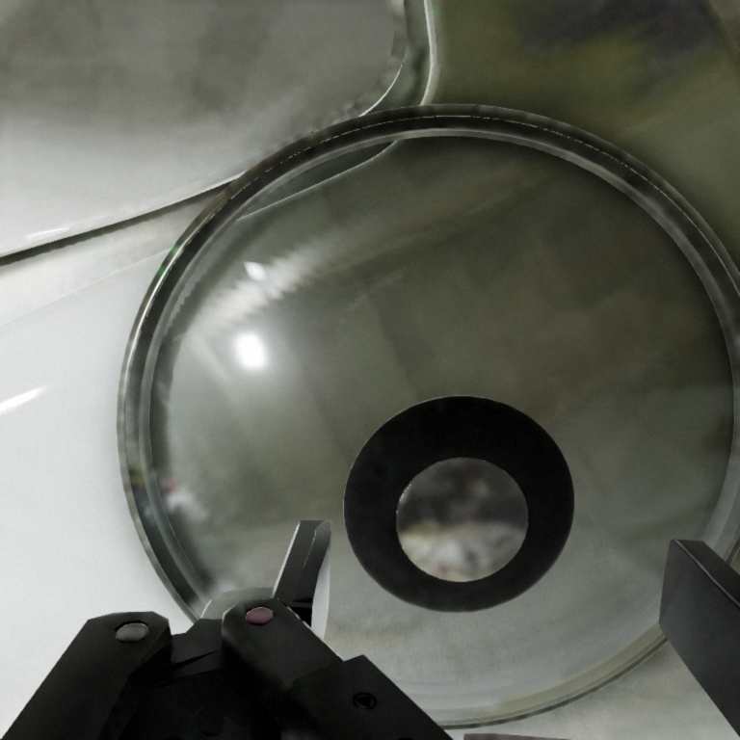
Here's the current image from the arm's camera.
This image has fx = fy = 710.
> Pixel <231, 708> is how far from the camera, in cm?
about 10.6 cm
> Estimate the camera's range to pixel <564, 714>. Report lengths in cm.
about 23.5 cm
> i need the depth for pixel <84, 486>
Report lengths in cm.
about 21.8 cm
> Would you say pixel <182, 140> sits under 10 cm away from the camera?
no
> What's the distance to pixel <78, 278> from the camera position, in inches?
about 9.0 in
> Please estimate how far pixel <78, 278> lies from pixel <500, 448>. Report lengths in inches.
about 6.0 in
